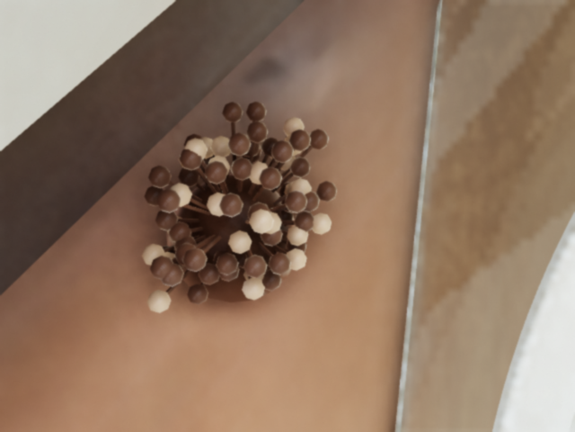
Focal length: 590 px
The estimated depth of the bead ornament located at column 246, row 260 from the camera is 184 mm.
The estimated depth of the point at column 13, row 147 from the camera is 165 mm.
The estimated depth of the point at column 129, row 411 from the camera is 206 mm.
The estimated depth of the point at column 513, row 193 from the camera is 163 mm.
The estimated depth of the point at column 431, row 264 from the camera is 219 mm.
